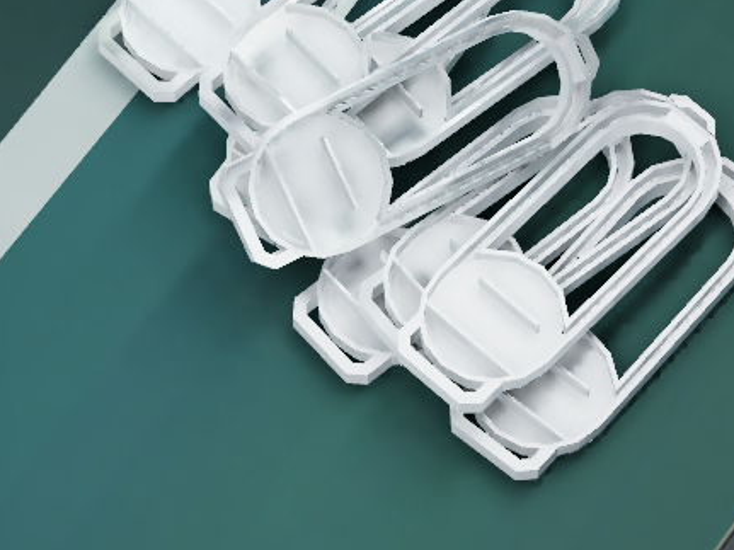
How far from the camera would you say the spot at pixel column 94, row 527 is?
6.9 ft
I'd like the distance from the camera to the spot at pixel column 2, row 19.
7.2 ft
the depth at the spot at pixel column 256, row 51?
7.0 ft
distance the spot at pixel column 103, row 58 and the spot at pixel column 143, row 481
0.7 ft
